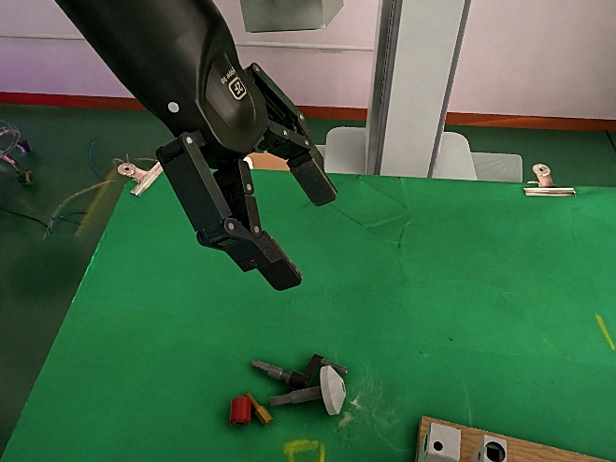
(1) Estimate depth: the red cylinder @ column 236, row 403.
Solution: Maybe 53.2 cm.
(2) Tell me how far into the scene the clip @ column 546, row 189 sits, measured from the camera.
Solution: About 78.2 cm.
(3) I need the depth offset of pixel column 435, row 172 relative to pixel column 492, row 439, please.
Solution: 115.3 cm behind.
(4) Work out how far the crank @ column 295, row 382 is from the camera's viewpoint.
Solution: Close to 55.0 cm.
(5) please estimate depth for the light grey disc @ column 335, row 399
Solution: It's 51.6 cm away.
